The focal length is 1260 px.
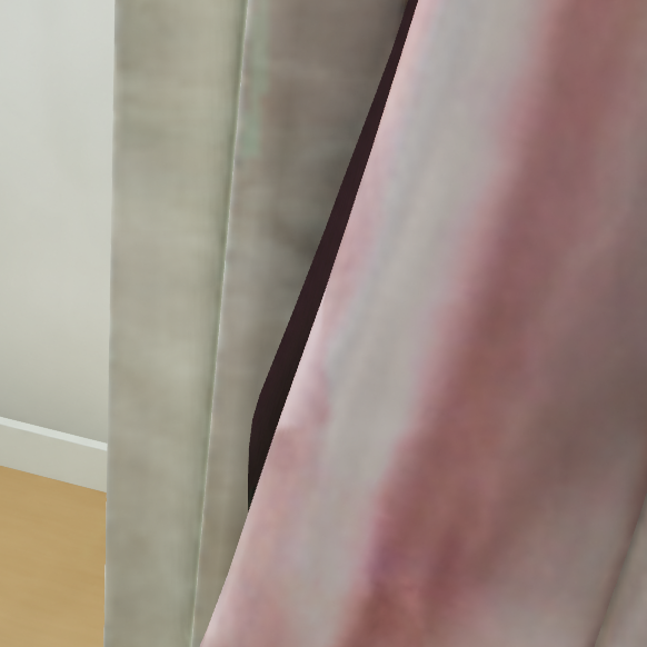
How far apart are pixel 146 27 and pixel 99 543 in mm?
1236

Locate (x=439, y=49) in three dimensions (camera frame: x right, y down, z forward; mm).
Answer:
(13, -31, 142)

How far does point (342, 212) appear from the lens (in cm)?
26.0

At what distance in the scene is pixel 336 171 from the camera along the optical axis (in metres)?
0.335

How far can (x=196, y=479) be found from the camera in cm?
44.2

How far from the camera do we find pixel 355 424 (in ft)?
0.572

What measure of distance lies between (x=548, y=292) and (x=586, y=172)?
0.058 ft

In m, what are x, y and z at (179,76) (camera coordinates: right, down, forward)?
(-0.039, -0.068, 0.342)

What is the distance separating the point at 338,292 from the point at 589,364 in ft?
0.112

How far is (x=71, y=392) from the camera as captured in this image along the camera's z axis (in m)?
1.483

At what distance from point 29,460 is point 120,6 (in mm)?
1287

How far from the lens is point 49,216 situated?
1.324m

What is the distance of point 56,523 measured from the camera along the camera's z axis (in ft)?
4.982

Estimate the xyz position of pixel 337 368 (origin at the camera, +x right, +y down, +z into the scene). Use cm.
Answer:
(0.2, 0.6, 17.0)

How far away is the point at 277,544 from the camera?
187 millimetres

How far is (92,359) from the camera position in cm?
144.2

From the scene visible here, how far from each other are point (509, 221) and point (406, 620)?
0.069m

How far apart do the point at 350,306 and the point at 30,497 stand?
1.441 meters
